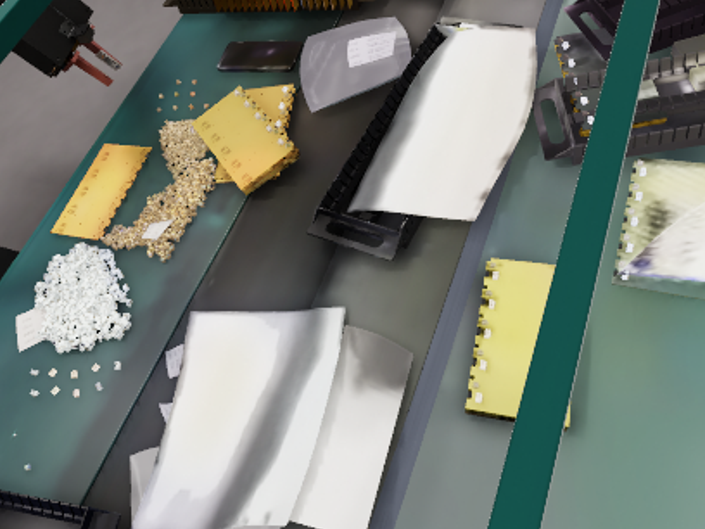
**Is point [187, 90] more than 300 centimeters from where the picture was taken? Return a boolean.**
false

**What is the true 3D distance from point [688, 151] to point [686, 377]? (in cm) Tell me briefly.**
Estimated: 33 centimeters.

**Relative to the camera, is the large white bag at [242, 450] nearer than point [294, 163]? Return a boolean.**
true

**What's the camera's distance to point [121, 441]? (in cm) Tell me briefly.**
Close to 85 centimeters.

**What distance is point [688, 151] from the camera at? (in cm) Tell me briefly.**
Point [688, 151] sits about 91 centimeters away.

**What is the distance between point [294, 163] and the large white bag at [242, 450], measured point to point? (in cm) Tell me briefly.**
They're about 48 centimeters apart.

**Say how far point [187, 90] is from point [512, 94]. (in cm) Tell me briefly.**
Estimated: 60 centimeters.

